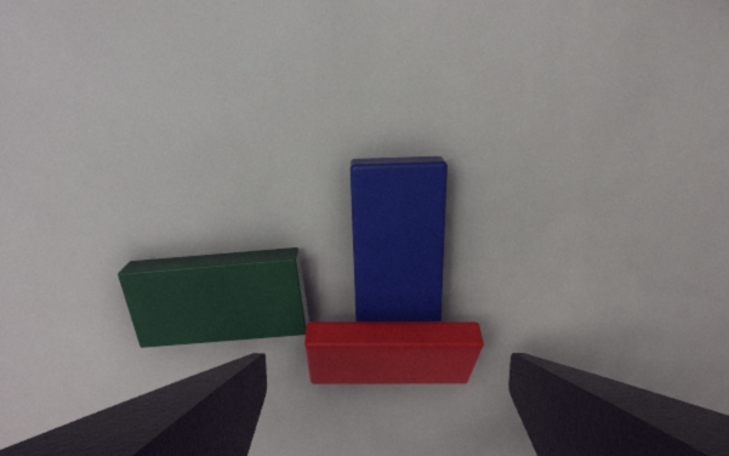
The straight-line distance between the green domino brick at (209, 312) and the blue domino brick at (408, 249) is 51 mm.
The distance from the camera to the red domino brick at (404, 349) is 111 mm.
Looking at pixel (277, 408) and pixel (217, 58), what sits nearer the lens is pixel (217, 58).
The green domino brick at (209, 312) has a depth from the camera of 114 mm.
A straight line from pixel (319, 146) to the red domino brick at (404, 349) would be 51 mm long.
